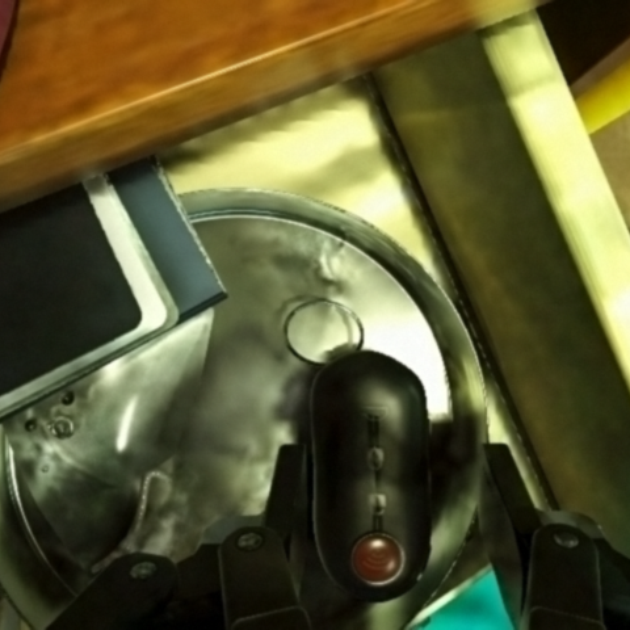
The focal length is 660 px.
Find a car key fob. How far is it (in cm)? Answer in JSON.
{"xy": [353, 433], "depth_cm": 17.1}
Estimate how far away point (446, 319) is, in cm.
18.2
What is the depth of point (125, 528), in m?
0.17
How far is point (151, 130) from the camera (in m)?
0.07
